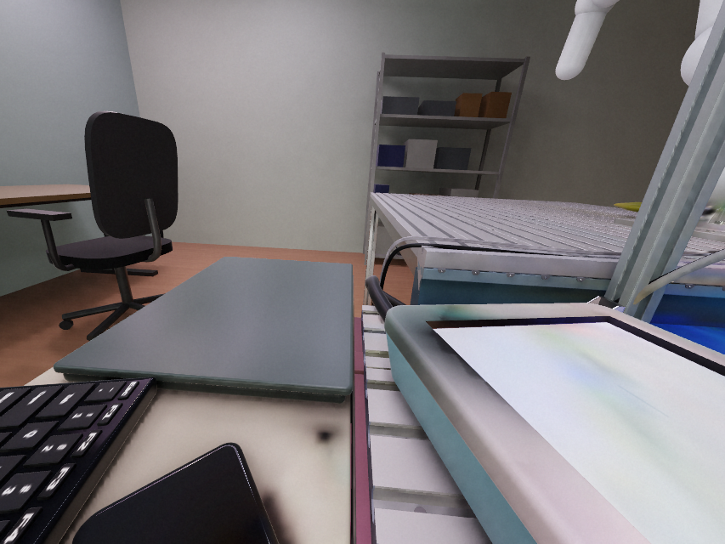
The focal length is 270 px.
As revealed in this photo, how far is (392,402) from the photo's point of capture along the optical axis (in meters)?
0.201

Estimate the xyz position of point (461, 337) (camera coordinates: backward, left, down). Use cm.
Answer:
(-20.1, -6.7, 4.6)

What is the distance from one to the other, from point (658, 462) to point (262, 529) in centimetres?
16.7

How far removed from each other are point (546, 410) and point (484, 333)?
0.071 metres

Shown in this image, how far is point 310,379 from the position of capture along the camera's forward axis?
0.606ft

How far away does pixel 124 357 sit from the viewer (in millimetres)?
183

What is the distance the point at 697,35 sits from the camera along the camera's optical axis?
0.636 m

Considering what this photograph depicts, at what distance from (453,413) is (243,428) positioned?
12.4cm

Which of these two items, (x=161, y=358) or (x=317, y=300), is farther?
(x=317, y=300)

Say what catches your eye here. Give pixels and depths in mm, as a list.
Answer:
- laptop (290, 357): 204 mm

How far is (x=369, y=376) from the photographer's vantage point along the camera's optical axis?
0.738 feet

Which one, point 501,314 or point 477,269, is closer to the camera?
point 501,314

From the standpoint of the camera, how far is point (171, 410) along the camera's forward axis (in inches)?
6.60

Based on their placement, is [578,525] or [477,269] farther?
[477,269]

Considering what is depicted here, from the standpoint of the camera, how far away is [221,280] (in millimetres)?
331

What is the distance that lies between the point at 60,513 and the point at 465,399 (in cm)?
17.7

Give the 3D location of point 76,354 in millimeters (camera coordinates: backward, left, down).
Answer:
(-180, 212, 60)

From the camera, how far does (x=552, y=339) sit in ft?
0.722
